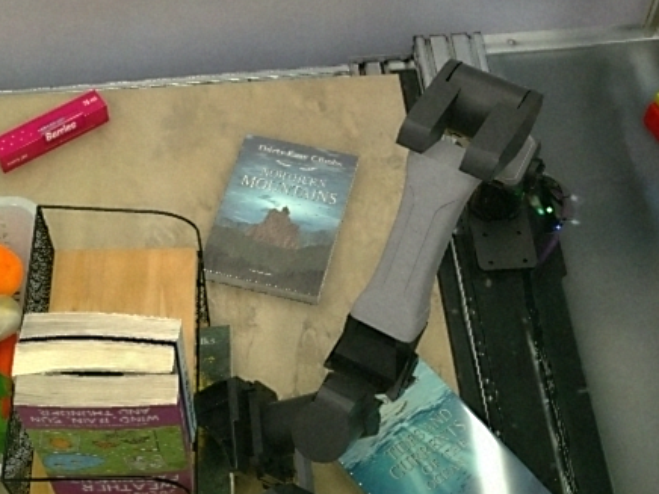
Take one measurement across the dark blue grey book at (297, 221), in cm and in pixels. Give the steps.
Physical span ≈ 15.1 cm
Opposite edges: (222, 200), (338, 234)
Span in pixels = √((338 − 222)² + (234 − 200)²) = 121 px
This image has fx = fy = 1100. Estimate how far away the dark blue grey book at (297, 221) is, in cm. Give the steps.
Depth = focal length × physical span ÷ span in pixels = 1100 × 15.1 ÷ 121 = 137.3 cm
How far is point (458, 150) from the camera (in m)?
0.996
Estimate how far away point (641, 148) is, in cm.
139.9
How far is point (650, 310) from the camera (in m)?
1.274
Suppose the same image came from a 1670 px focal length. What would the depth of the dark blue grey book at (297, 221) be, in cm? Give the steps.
Depth = focal length × physical span ÷ span in pixels = 1670 × 15.1 ÷ 121 = 208.4 cm
